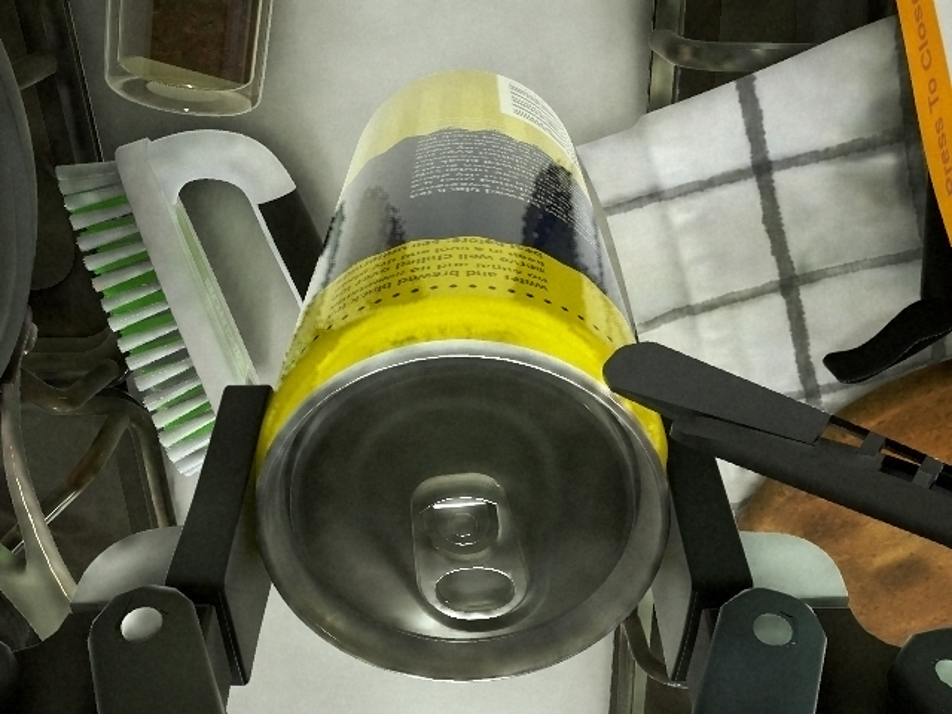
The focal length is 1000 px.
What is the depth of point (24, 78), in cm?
27.5
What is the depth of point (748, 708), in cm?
10.2
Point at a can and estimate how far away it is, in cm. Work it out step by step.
Position in the image: (490, 507)
Opposite edges: (296, 322), (667, 449)
Apparent size = sqrt((667 - 296)^2 + (449 - 322)^2) = 392 px
Actual size ≈ 5.4 cm
Distance = focal length * actual size / apparent size = 1000 * 5.4 / 392 = 13.8 cm
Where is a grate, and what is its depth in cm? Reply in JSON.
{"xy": [58, 64], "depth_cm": 29.3}
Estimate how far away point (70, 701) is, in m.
0.108
